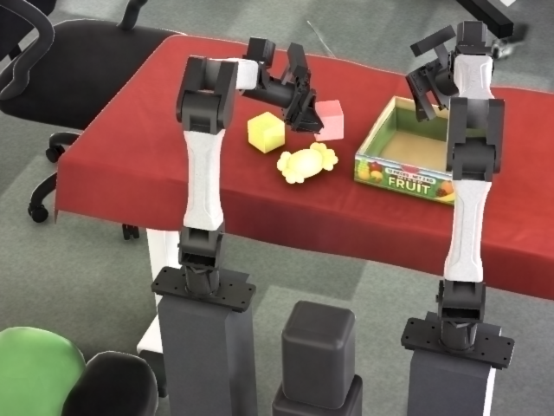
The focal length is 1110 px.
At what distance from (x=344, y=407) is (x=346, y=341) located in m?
0.16

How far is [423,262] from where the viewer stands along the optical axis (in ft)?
7.67

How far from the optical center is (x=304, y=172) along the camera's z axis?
2.41 m

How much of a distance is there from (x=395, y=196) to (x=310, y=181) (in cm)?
19.0

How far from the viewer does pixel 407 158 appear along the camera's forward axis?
2478 mm

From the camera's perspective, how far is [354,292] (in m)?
3.26

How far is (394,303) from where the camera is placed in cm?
322.0

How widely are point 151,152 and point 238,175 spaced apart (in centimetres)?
22.3

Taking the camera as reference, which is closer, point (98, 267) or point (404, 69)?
point (98, 267)

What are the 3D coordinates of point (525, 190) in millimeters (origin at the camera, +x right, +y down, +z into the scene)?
(534, -38, 2383)

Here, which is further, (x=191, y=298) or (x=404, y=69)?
(x=404, y=69)

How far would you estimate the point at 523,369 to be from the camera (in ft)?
9.85

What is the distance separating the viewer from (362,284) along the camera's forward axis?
3.29 metres

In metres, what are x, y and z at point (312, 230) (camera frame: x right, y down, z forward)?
(0.077, 0.049, 2.387)

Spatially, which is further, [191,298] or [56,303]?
[56,303]

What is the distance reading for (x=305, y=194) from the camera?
2393mm

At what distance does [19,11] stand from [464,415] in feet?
5.91
